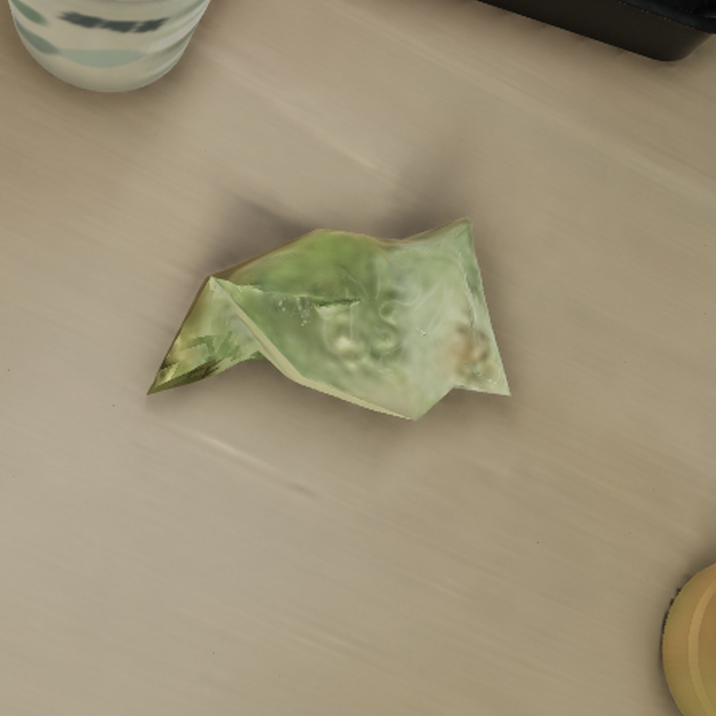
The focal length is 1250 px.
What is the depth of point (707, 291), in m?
0.43
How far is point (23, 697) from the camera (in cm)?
33.9
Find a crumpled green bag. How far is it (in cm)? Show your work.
Position in the image: (421, 289)
Endpoints: (172, 341), (488, 314)
Apparent size = sqrt((488 - 172)^2 + (341 - 314)^2) = 317 px
Physical size ≈ 9.1 cm
Distance = focal length * physical size / apparent size = 1250 * 9.1 / 317 = 35.9 cm
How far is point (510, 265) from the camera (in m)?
0.41
